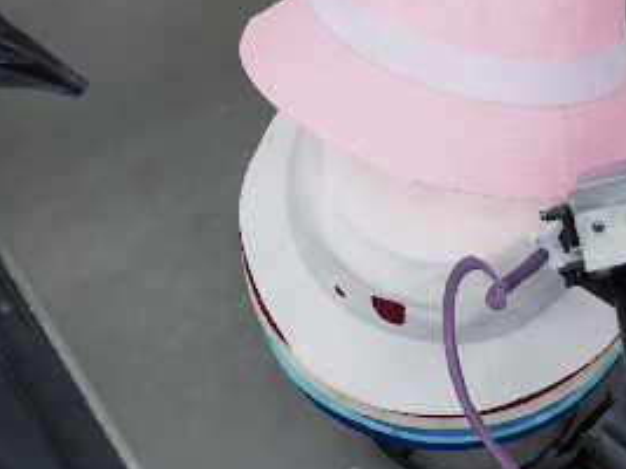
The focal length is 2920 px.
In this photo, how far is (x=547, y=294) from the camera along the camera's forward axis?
5.312 ft

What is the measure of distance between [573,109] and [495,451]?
185mm

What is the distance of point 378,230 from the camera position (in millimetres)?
1577

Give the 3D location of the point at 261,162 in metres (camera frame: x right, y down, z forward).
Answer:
(-0.030, -0.042, 1.699)

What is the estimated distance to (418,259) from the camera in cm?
157.1

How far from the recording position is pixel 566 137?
4.961 ft

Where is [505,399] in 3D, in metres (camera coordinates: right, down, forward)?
(0.109, 0.093, 1.653)

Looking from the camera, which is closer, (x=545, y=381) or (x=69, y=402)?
(x=545, y=381)

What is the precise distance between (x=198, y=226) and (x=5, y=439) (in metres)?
0.199

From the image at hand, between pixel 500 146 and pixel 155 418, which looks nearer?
pixel 500 146

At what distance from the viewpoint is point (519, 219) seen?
157.3cm

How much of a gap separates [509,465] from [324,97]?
0.215 metres

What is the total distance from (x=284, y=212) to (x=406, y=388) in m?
0.122

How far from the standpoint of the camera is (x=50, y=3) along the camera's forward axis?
2042 millimetres

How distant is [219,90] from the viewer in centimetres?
200.3

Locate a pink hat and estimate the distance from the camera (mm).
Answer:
(465, 83), 1497 mm

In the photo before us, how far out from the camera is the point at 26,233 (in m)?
1.952
